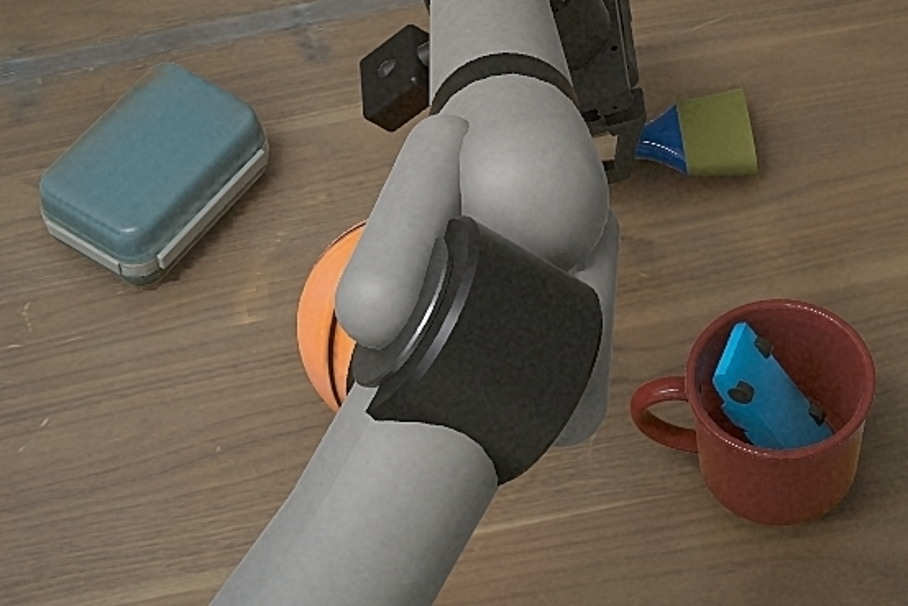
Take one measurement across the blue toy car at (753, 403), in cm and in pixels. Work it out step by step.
Real size ≈ 3.6 cm
Edges: (732, 420), (787, 377)
Size in the image = √((787 − 732)² + (420 − 377)²) = 70 px
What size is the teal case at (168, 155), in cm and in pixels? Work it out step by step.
Real size ≈ 11.9 cm
Edges: (76, 252), (229, 93)
Size in the image = √((229 − 76)² + (252 − 93)²) = 221 px
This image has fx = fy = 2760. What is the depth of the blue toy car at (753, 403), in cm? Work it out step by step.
Distance from the camera = focal length × real size ÷ size in the image = 2760 × 3.6 ÷ 70 = 141.9 cm
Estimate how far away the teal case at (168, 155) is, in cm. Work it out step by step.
Distance from the camera = focal length × real size ÷ size in the image = 2760 × 11.9 ÷ 221 = 148.6 cm
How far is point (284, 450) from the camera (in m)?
1.421
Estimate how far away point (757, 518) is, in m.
1.376
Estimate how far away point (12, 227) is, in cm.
151.6
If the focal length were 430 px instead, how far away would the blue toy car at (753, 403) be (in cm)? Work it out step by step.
Distance from the camera = focal length × real size ÷ size in the image = 430 × 3.6 ÷ 70 = 22.1 cm
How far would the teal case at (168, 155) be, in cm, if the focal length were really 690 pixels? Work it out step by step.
Distance from the camera = focal length × real size ÷ size in the image = 690 × 11.9 ÷ 221 = 37.2 cm
